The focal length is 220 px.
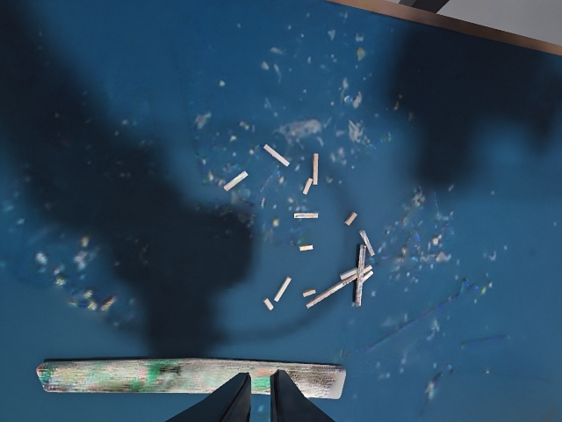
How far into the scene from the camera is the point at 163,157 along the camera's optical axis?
0.174 meters

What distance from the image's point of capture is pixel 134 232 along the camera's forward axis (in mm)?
180

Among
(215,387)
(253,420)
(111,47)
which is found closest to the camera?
(111,47)

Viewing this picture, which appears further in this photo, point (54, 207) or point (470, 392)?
point (470, 392)

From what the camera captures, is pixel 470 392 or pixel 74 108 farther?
pixel 470 392

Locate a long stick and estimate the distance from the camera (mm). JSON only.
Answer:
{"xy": [359, 280], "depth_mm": 193}

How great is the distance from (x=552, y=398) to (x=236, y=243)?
1.263ft

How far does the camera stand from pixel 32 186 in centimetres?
16.9

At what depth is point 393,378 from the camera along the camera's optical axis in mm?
219

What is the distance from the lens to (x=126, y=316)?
0.189 m

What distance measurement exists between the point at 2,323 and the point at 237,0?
32.3 cm

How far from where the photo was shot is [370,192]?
0.191 metres

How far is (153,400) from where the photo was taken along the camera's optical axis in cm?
20.1

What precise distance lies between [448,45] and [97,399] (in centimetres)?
43.5

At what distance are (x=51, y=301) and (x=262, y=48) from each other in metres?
0.271

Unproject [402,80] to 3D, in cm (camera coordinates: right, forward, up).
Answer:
(10.2, 18.1, 10.9)

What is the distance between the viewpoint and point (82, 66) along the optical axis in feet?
0.528

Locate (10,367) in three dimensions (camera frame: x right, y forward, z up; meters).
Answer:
(-0.234, 0.186, -0.135)
